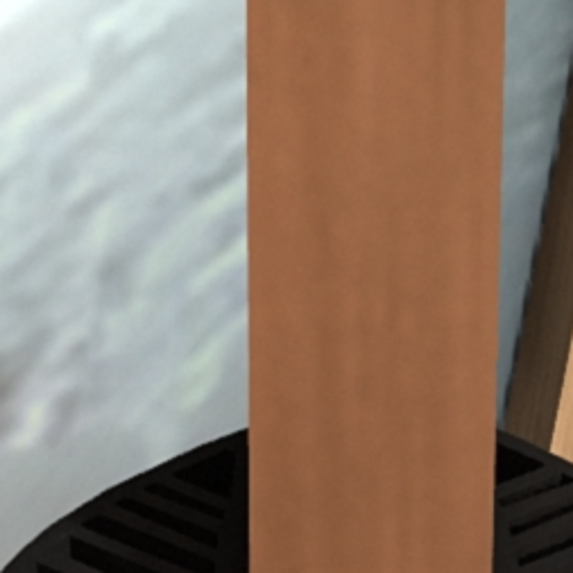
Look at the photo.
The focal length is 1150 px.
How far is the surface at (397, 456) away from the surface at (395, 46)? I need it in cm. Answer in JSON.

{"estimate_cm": 2.4}

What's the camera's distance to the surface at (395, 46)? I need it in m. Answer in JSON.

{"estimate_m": 0.064}

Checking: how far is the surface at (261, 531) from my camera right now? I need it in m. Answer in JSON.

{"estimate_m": 0.069}

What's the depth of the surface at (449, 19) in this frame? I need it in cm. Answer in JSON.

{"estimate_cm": 6.4}

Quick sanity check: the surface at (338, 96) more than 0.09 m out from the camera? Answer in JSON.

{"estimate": false}

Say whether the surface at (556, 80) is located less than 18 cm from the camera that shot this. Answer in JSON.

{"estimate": false}

